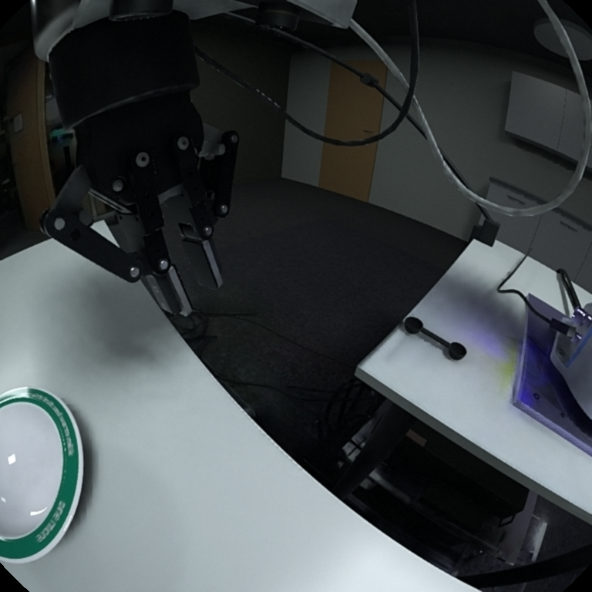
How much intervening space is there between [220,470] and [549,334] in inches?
19.64

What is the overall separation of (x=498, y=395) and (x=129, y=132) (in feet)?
1.26

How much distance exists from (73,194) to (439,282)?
487 mm

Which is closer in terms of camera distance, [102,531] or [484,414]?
[102,531]

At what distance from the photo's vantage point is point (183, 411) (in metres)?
0.23

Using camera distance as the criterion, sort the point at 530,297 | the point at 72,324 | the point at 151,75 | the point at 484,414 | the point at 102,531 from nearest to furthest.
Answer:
the point at 151,75 → the point at 102,531 → the point at 484,414 → the point at 72,324 → the point at 530,297

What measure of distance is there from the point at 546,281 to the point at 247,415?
0.76 metres

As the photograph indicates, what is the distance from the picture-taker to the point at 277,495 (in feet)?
0.58

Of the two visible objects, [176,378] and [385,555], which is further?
[176,378]

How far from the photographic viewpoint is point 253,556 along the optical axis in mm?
132

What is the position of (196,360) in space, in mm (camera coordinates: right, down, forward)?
(-111, 71, 285)

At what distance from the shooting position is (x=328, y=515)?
16.4cm

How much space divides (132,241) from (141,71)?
91 millimetres

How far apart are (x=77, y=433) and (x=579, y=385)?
1.626ft

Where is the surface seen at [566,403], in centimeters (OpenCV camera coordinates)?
(33.2, 13.2, 20.1)

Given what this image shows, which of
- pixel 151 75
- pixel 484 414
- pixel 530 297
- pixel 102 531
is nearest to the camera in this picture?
pixel 151 75

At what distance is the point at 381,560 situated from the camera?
130 mm

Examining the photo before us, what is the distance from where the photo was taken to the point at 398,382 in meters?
0.25

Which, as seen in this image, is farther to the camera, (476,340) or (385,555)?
(476,340)

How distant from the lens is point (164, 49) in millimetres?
71

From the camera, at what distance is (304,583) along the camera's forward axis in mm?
116

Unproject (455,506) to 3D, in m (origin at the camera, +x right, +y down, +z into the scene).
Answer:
(0.384, 0.505, 0.443)

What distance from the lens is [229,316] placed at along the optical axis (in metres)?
1.46
